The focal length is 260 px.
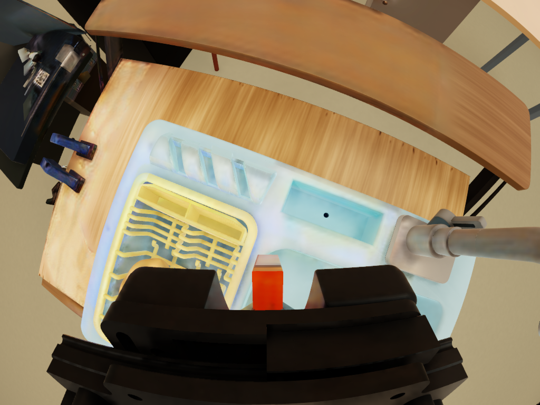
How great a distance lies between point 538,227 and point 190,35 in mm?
335

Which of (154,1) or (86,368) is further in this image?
(154,1)

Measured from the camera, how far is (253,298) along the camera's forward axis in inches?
4.84

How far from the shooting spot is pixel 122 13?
0.793ft

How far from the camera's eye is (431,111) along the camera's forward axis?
0.743 feet

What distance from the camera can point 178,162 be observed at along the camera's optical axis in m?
0.232

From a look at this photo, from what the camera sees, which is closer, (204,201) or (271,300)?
(271,300)

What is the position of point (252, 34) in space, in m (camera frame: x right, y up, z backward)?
(-0.019, 0.176, -0.234)

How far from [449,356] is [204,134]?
0.241 meters

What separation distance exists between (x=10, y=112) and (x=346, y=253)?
0.770 metres

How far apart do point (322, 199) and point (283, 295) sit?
4.46 inches

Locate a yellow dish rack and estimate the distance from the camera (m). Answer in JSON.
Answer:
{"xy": [165, 202], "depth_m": 0.261}

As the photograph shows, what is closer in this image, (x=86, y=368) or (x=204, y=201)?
(x=86, y=368)

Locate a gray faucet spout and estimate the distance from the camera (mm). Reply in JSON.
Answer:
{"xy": [471, 233], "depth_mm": 135}

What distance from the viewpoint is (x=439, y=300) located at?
219 millimetres

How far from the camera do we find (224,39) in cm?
23.4

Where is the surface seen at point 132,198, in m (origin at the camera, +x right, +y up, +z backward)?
(-0.129, 0.004, -0.222)

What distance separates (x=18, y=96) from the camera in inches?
15.26

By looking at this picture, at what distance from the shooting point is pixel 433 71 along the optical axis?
23.2cm
